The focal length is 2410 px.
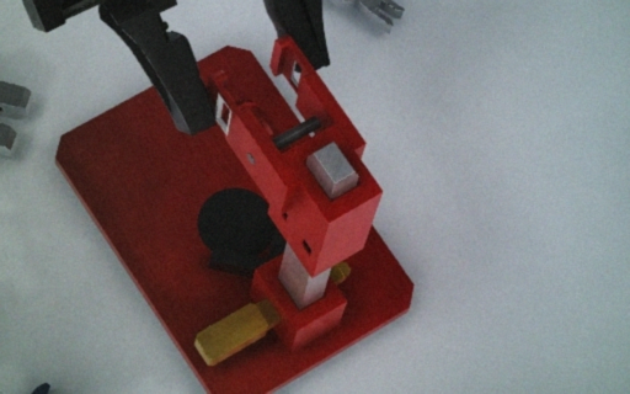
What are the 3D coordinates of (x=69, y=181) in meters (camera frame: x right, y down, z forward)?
(-0.126, -0.008, 1.235)

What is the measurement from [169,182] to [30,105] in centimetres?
8.4

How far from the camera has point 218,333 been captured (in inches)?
46.60

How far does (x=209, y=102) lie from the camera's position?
108.6 cm

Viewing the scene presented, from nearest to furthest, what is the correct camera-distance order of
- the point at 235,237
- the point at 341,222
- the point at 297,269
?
the point at 341,222, the point at 297,269, the point at 235,237

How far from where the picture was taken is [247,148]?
1.072m

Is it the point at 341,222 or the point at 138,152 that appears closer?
the point at 341,222

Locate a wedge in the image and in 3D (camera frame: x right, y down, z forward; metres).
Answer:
[238, 326], at (-0.038, 0.064, 1.186)

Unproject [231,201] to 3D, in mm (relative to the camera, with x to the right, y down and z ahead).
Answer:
(-43, 2, 1237)

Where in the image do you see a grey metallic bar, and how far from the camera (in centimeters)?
(322, 169), 104.4 centimeters

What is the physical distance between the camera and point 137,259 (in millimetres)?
1219

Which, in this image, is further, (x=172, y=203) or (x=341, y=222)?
(x=172, y=203)

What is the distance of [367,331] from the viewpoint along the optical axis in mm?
1217

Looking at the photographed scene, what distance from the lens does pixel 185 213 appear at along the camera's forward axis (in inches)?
48.47

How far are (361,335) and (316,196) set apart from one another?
181mm

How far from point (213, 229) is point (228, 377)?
3.13 inches

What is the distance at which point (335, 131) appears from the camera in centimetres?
106.3

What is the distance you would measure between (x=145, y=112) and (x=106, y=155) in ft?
0.105

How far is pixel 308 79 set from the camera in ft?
3.516
